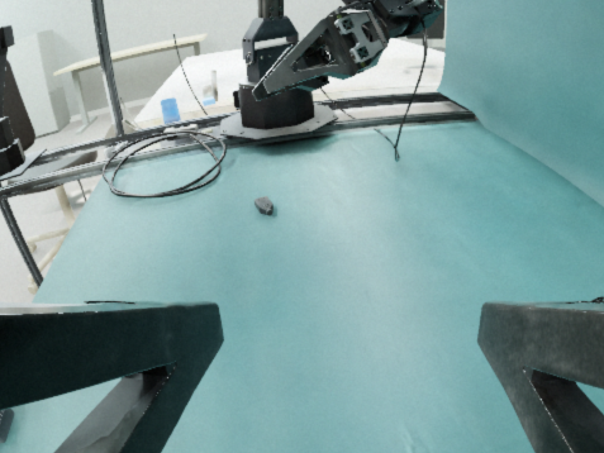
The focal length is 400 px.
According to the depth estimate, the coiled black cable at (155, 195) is 52 centimeters from the camera.
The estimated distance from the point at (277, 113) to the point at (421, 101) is 39 centimeters.
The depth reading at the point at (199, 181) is 58 centimeters.
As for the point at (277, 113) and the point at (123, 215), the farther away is the point at (277, 113).
